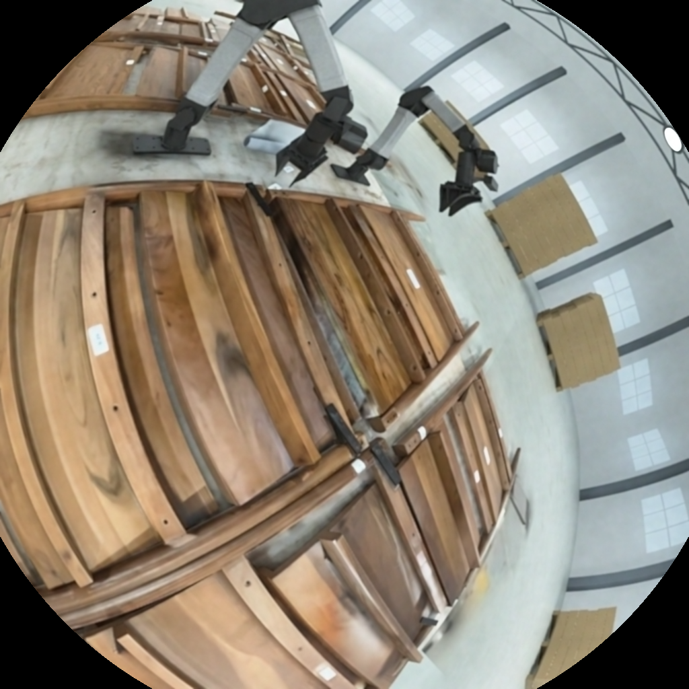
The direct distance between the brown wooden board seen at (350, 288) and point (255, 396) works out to 0.34 m.
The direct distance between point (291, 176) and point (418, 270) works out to 0.53 m.
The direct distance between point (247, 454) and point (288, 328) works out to 0.23 m.
